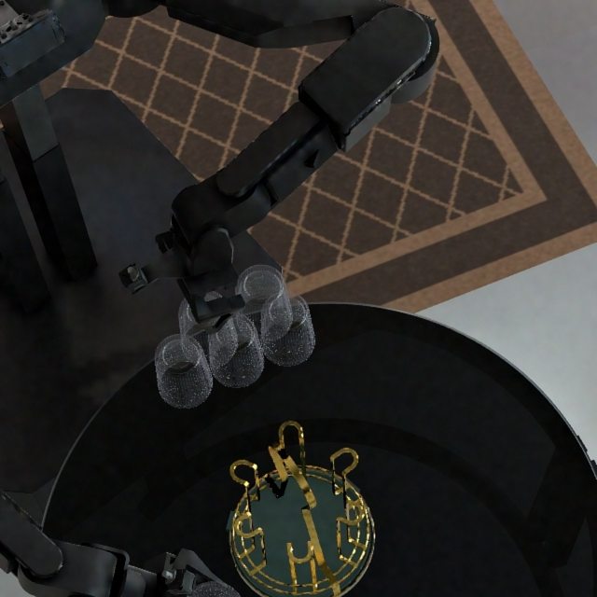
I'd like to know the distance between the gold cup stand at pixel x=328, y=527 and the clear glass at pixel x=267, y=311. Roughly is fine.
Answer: 31 centimetres
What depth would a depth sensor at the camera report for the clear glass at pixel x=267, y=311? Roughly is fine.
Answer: 206 centimetres
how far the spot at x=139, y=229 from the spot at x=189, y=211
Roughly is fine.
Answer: 74 centimetres
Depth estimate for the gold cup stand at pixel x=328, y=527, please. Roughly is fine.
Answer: 209 centimetres
